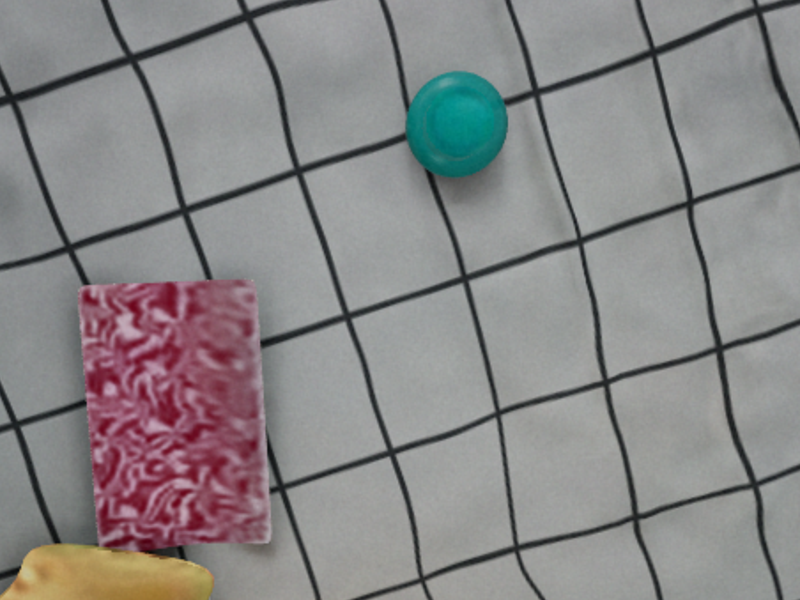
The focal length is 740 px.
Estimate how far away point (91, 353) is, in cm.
22.7
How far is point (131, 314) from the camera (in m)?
0.23
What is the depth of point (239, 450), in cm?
23.9
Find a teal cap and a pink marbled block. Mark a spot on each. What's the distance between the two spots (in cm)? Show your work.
Teal cap: pixel (461, 135), depth ≈ 21.9 cm
Pink marbled block: pixel (142, 372), depth ≈ 23.5 cm
Offset in the image plane ≈ 12.1 cm
Depth offset = 23.5 − 21.9 = 1.6 cm
Straight-line distance = √(offset in the image plane² + depth offset²) = √(12.1² + 1.6²) = 12.2 cm
